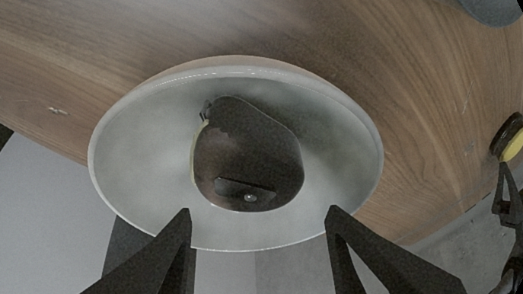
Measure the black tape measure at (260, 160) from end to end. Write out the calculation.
True size ≈ 6.0 cm
Edges: (191, 142), (304, 172)
Size in pixels = √((304 - 191)² + (172 - 142)²) = 117 px
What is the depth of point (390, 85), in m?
0.12
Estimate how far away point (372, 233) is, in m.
0.07
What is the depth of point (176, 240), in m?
0.08
